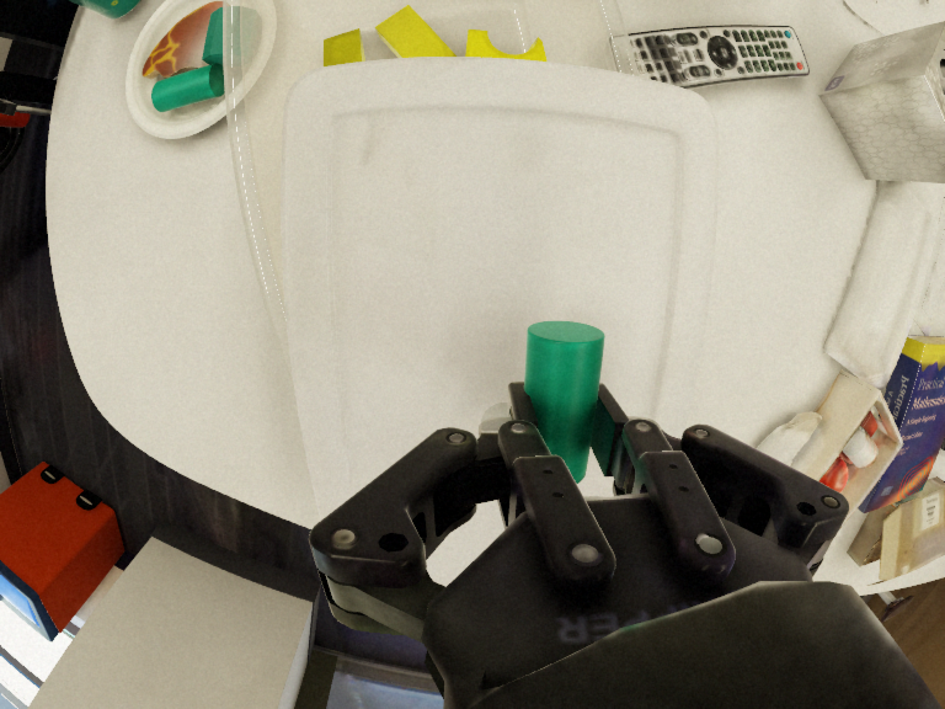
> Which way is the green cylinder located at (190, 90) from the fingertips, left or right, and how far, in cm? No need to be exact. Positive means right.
-25
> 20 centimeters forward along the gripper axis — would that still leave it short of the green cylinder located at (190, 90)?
No
